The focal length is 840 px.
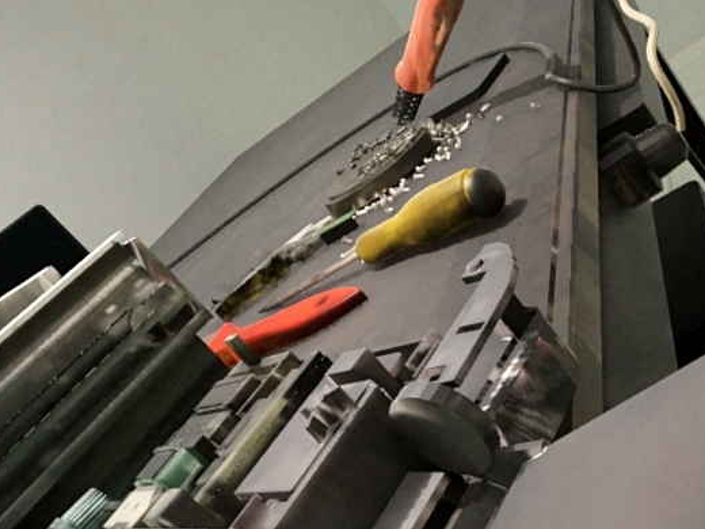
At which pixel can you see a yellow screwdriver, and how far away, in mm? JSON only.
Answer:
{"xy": [464, 196], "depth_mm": 407}

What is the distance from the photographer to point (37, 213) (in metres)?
0.64

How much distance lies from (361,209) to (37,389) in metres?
0.30

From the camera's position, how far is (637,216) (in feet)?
1.77

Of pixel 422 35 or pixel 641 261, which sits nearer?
pixel 641 261

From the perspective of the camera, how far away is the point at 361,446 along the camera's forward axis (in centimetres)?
22.6

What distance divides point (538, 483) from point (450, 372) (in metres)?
0.04

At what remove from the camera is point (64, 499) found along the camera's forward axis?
365mm

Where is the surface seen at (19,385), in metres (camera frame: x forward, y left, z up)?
(0.364, 0.131, -0.049)

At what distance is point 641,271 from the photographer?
471 mm

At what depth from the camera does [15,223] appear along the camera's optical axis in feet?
2.07

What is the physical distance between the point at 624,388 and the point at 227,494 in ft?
0.54

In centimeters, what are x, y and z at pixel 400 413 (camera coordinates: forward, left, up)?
(22.6, -1.3, -4.0)

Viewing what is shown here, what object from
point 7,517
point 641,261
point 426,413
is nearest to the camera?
point 426,413

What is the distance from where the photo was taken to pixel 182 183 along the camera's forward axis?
1.58 meters

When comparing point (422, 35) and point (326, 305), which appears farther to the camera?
point (422, 35)

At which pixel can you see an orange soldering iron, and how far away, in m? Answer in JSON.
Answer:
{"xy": [427, 49], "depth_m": 0.580}

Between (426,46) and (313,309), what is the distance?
21.9 centimetres

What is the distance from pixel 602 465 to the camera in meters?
0.16

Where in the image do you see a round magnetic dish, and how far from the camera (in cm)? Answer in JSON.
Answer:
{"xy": [372, 171], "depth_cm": 61.3}
